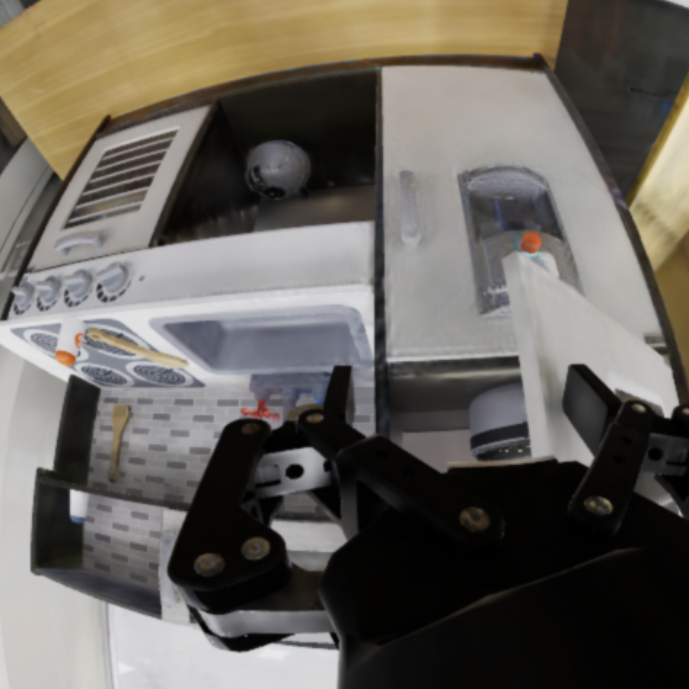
(1) please estimate depth for pixel (x=386, y=356)
Options: 34 cm | 18 cm
Solution: 34 cm
(2) please estimate depth for pixel (x=437, y=181)
Options: 188 cm | 89 cm | 399 cm | 42 cm
Solution: 42 cm
(3) How far apart are the sink basin at (x=278, y=327) and the oven door at (x=117, y=188) in real space, point to point?
Options: 19 cm | 37 cm
Solution: 37 cm
(4) Compare the depth of the grey kettle at (x=261, y=162) and the sink basin at (x=278, y=327); which is closer to the camera?
Options: the sink basin | the grey kettle
Solution: the sink basin
(5) Say how far the grey kettle at (x=261, y=162) is from pixel (x=613, y=370).
Options: 67 cm | 46 cm | 31 cm
Solution: 67 cm
(6) What's the distance to pixel (x=316, y=412) from the camera position?
Options: 23 cm | 11 cm | 6 cm
Solution: 11 cm
